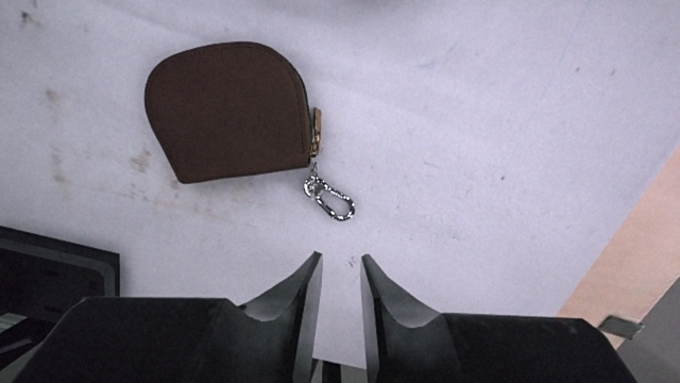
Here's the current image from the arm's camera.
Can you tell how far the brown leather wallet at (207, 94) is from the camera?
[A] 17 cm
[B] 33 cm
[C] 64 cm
A
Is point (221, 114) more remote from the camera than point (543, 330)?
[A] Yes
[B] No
A
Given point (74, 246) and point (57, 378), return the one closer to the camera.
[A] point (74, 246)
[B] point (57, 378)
B
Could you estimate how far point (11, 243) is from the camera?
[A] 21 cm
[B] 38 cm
A
